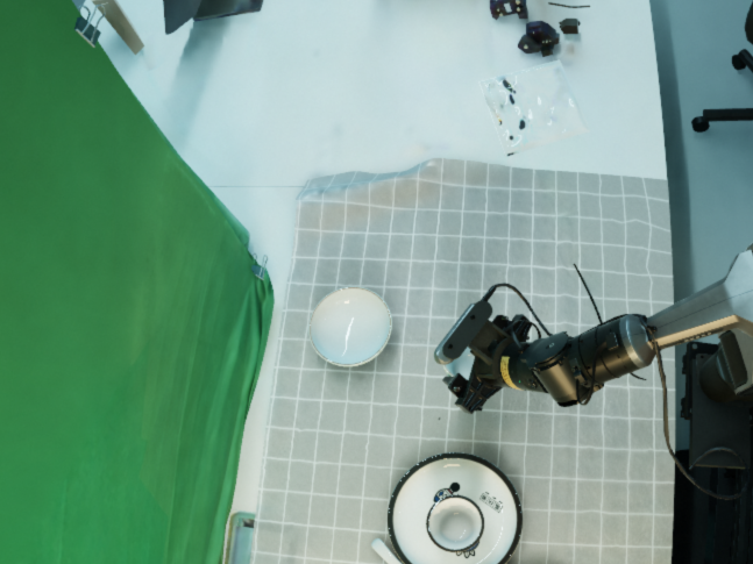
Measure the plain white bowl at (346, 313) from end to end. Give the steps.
Actual size ≈ 12.7 cm
Edges: (308, 326), (391, 326)
Apparent size = 391 - 308 = 83 px
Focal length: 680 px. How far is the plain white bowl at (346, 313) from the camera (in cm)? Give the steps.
Depth = focal length * actual size / apparent size = 680 * 12.7 / 83 = 104.0 cm
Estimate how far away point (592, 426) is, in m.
0.986
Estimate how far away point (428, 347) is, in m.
1.030
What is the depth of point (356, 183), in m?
1.103
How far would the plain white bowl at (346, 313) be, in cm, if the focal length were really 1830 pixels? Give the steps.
Depth = focal length * actual size / apparent size = 1830 * 12.7 / 83 = 280.0 cm
